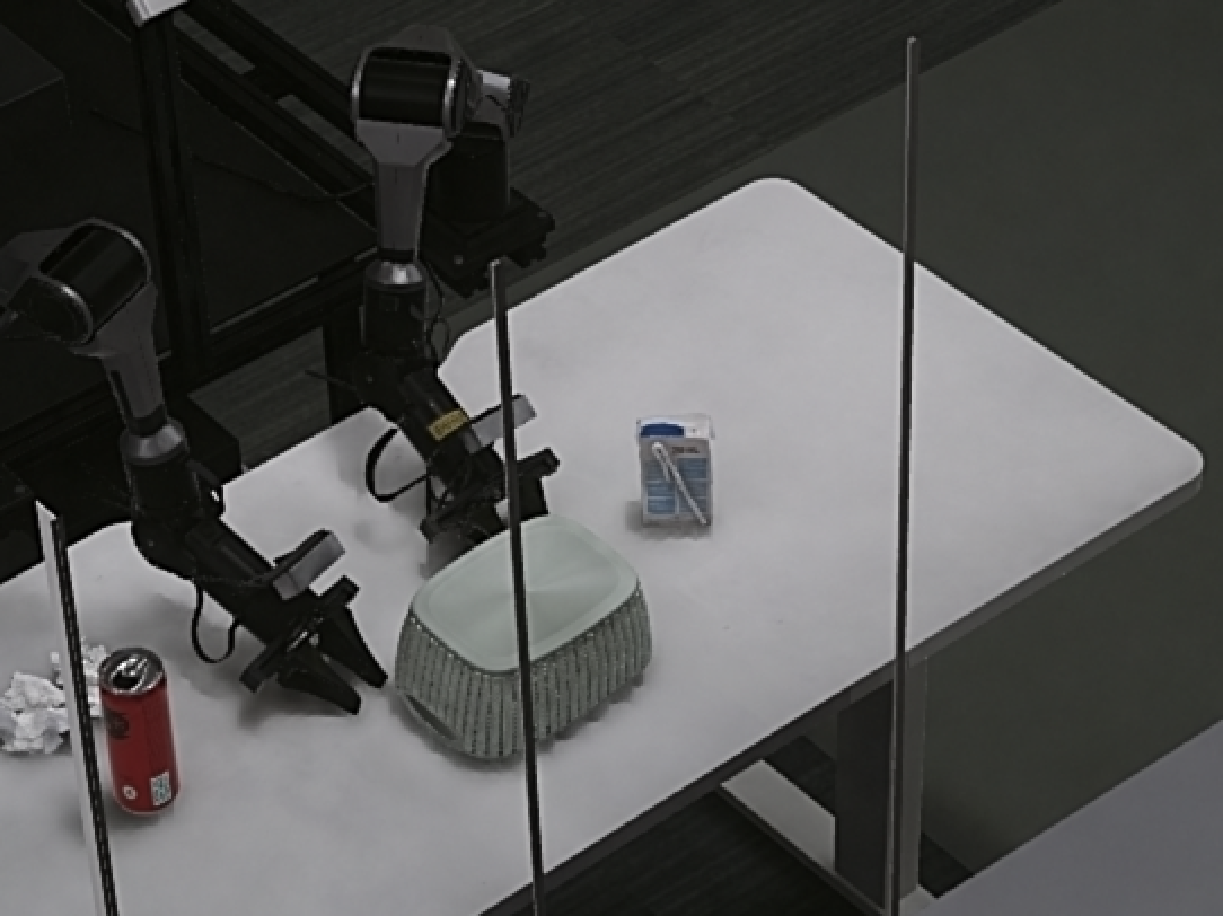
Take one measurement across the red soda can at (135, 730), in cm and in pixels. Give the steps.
Actual size: about 5.7 cm
Edge pixels: (104, 735), (172, 726)
Size in pixels = sqrt((172 - 104)^2 + (735 - 726)^2) = 69 px
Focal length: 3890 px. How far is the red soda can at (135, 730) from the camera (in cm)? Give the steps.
Depth = focal length * actual size / size in pixels = 3890 * 5.7 / 69 = 321.3 cm
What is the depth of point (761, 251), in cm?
379.5
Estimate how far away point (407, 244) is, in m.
3.452
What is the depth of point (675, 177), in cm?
512.9
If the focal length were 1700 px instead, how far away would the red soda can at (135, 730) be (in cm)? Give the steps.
Depth = focal length * actual size / size in pixels = 1700 * 5.7 / 69 = 140.4 cm
